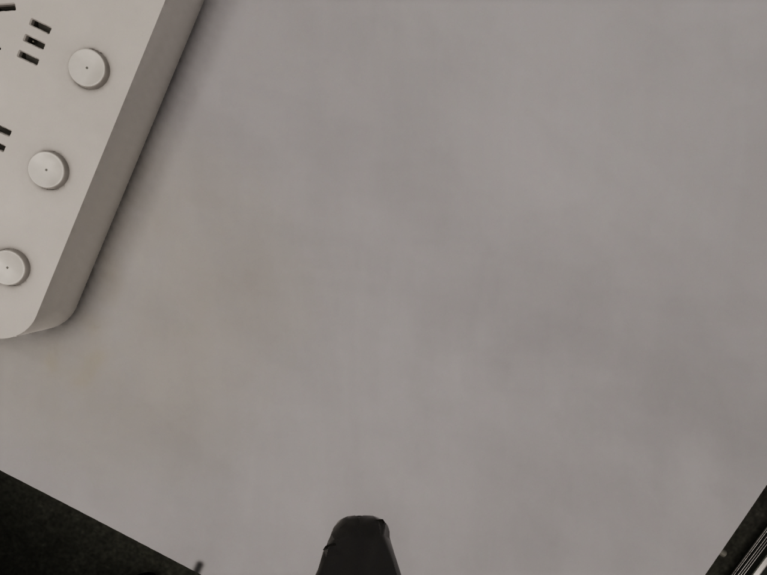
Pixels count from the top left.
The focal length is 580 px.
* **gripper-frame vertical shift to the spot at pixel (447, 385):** down 0.086 m
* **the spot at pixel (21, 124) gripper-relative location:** left 0.132 m, up 0.033 m, forward 0.164 m
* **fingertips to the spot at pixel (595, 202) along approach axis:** 0.182 m
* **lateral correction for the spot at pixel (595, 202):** right
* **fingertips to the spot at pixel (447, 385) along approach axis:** 0.153 m
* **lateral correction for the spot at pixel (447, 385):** right
